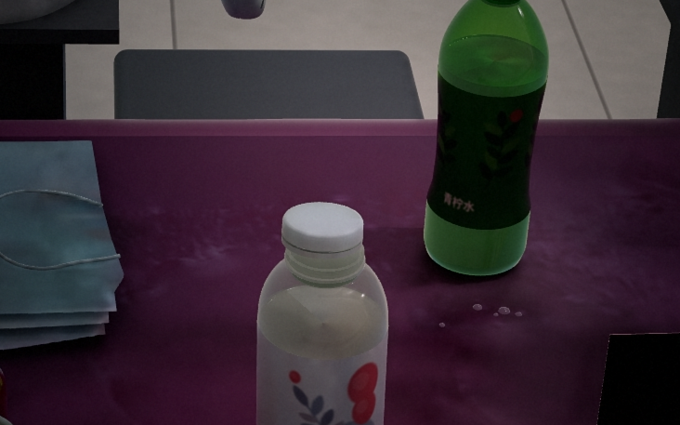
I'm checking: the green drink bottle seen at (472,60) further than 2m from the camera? No
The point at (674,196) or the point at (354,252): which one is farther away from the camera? The point at (674,196)
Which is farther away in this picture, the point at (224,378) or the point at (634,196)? The point at (634,196)
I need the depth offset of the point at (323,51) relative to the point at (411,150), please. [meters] 0.73m
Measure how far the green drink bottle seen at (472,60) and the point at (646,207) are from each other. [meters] 0.22m
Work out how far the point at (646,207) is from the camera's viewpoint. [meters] 1.39m
